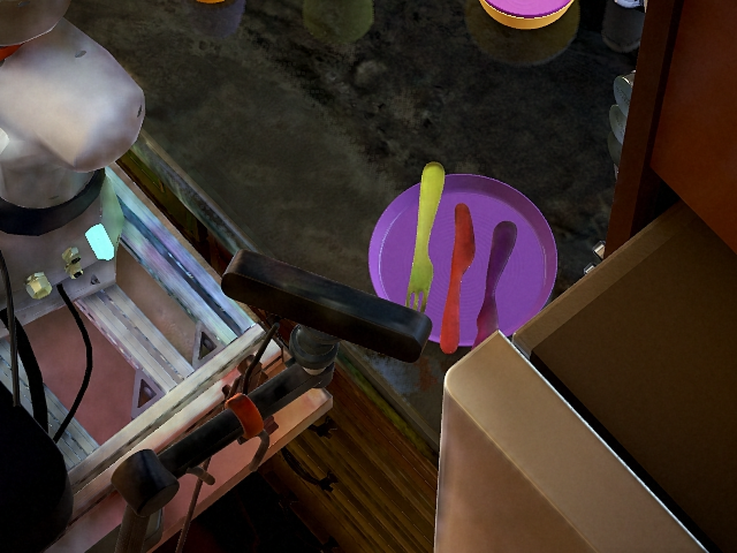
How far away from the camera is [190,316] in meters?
2.91

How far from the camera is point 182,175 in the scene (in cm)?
293.9

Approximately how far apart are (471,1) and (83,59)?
1.941 ft

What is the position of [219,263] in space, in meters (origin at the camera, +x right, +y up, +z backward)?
(-0.159, 0.014, -3.109)

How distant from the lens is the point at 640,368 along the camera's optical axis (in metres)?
1.95

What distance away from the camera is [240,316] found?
113.61 inches

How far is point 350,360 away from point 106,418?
0.25 m

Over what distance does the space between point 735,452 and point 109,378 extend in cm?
109.6

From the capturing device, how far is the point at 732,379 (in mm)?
1946

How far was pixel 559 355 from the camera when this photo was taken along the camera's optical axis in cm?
195.3

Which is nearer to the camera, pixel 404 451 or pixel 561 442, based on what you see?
pixel 561 442

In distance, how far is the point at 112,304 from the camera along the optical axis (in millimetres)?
2902

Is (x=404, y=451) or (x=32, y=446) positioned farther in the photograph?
(x=404, y=451)

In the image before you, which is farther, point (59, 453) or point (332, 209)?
point (332, 209)

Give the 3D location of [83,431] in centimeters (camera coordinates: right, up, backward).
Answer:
(-27.7, -15.0, -283.5)

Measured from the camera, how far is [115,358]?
2.91m

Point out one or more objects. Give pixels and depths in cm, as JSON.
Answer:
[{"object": "lime green utensil", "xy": [423, 272], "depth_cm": 288.2}, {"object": "yellow orange bowl", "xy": [531, 23], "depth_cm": 297.7}, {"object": "red orange utensil", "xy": [464, 262], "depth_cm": 288.5}, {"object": "purple utensil", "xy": [499, 254], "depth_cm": 289.1}]

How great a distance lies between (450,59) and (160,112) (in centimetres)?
30.2
